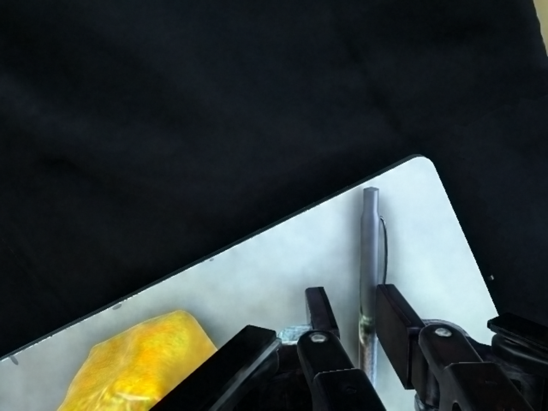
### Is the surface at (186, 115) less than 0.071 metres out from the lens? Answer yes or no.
No.

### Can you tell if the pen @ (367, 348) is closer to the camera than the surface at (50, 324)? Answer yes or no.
Yes.

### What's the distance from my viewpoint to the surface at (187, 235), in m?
Maybe 0.181 metres.

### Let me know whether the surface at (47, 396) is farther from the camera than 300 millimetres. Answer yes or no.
No.

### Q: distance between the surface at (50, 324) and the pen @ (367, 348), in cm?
approx 14.7 centimetres

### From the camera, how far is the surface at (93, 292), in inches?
It's 7.6 inches away.

